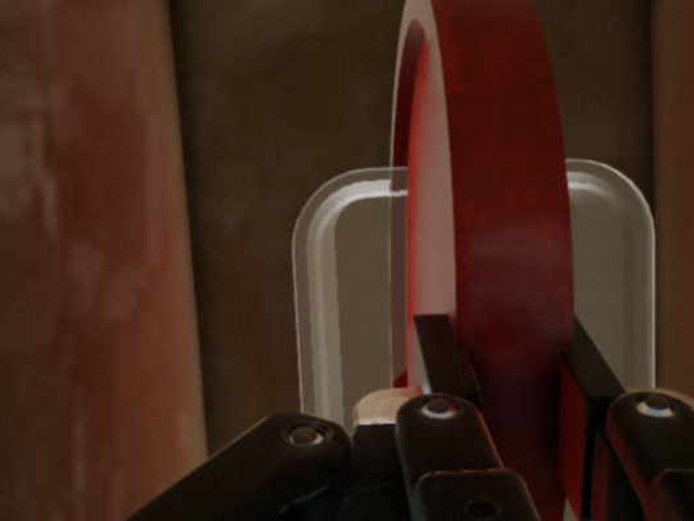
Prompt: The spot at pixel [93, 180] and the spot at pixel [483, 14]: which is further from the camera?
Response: The spot at pixel [93, 180]

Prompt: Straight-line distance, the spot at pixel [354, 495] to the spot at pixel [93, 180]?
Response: Approx. 118 millimetres

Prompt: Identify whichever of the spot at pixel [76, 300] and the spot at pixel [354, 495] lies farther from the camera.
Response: The spot at pixel [76, 300]

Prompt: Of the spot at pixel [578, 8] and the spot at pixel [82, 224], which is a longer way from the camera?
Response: The spot at pixel [578, 8]

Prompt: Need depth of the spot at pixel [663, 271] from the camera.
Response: Approx. 333 millimetres

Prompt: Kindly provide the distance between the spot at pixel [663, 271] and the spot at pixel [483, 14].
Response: Approx. 188 millimetres

